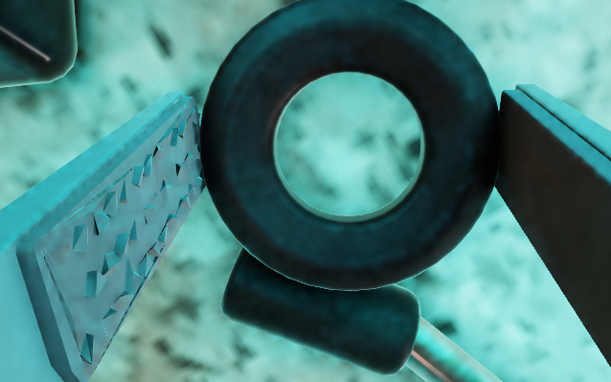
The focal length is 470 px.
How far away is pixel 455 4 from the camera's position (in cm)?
11.2

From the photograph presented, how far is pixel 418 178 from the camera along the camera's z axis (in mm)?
93

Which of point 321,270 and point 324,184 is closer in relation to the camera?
point 321,270

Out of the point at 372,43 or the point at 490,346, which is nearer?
the point at 372,43

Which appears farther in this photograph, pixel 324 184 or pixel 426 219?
pixel 324 184

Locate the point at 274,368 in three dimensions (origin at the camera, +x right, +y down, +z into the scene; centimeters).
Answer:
(-0.9, 5.1, 13.7)

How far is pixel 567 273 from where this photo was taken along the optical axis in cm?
6.3

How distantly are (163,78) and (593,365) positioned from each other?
140mm

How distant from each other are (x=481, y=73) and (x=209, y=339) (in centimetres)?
10.1

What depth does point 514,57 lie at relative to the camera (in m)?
0.113

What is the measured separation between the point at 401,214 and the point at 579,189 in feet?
0.125

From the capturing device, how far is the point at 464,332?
5.11 inches

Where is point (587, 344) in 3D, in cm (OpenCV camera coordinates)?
(7.8, 4.2, 12.8)

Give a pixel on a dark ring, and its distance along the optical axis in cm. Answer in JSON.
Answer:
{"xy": [358, 37], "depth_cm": 8.5}

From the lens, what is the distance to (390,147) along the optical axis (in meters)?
0.120

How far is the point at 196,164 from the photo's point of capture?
0.096 metres

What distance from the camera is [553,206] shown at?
6.7cm

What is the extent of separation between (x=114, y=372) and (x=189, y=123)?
9.0 cm
